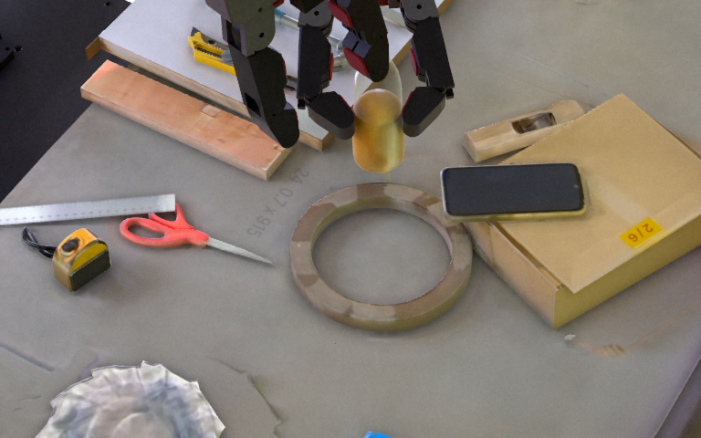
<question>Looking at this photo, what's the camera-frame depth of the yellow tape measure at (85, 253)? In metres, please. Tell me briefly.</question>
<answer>Maybe 2.20 meters.</answer>
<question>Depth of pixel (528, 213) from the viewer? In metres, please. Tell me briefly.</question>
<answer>Depth: 2.21 meters.</answer>
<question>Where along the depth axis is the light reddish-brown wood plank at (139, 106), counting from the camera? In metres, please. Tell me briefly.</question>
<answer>Somewhere near 2.40 meters.</answer>
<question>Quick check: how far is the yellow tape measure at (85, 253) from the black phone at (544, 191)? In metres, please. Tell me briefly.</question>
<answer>approx 0.53 meters</answer>
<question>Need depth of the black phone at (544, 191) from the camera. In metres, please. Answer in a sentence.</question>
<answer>The camera is 2.23 meters from the black phone at (544, 191).</answer>
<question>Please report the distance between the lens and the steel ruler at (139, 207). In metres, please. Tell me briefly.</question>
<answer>Close to 2.30 meters.</answer>
